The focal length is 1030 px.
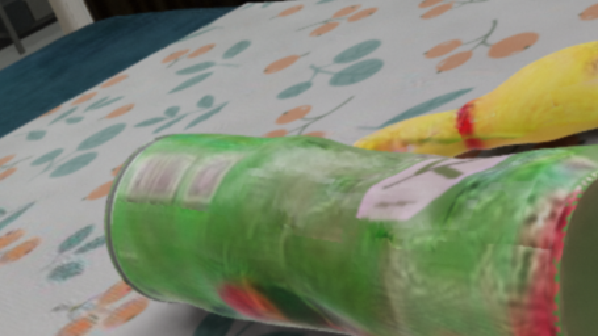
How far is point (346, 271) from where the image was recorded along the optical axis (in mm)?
291

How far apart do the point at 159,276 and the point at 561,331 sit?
17.5 cm

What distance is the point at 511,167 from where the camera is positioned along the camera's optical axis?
26.2cm

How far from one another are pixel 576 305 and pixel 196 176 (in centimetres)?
15.3

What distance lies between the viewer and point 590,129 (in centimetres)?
41.1

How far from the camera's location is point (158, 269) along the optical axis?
37.1 cm

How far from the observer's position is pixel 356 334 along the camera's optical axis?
30.7 centimetres

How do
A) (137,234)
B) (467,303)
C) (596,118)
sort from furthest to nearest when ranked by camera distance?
(596,118)
(137,234)
(467,303)

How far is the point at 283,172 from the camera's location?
325 mm

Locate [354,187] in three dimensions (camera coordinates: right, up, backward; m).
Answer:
(0.016, -0.006, -0.301)

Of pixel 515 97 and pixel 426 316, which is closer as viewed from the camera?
pixel 426 316

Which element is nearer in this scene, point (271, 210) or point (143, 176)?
point (271, 210)

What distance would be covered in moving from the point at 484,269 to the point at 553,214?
0.85 inches

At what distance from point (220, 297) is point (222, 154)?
49mm

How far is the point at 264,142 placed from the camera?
0.351 meters

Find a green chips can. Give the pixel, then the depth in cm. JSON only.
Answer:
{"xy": [358, 221], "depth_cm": 29.1}

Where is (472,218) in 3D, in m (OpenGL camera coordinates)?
(0.043, -0.013, -0.255)

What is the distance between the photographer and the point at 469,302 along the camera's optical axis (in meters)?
0.254
